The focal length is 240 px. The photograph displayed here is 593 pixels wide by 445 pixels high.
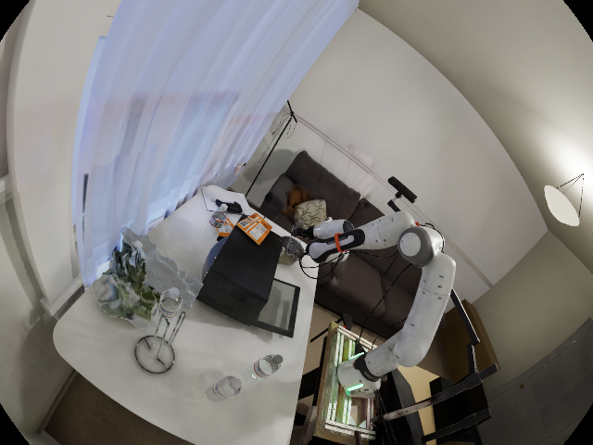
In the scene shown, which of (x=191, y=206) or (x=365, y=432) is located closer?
(x=365, y=432)

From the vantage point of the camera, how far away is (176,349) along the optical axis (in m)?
0.600

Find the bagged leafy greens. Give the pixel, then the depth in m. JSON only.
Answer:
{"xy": [129, 278], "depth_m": 0.615}

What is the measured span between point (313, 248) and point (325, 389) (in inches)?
22.35

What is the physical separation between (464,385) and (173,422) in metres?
0.864

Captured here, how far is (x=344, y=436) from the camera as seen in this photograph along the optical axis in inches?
24.46

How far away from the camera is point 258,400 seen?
61.8 centimetres

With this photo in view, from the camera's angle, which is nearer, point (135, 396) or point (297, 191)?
point (135, 396)

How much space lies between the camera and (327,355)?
916mm

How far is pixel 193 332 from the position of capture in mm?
679

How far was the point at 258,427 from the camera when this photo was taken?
0.540 meters

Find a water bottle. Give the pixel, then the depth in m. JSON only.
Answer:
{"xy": [218, 387], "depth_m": 0.472}

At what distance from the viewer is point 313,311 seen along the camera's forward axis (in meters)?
2.149

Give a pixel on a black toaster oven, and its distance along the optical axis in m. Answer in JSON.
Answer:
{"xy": [240, 278], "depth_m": 0.712}

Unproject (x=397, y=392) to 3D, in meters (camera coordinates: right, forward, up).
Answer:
(0.411, 0.745, -0.695)

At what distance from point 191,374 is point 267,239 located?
1.869 ft

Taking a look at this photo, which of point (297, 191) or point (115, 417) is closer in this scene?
point (115, 417)

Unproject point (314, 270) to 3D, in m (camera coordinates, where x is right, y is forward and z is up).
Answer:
(0.102, 1.327, -0.269)

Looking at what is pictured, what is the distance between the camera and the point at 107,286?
521 millimetres

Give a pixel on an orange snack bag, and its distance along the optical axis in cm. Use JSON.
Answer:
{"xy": [254, 230], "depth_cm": 89.5}

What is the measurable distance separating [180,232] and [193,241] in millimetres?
72
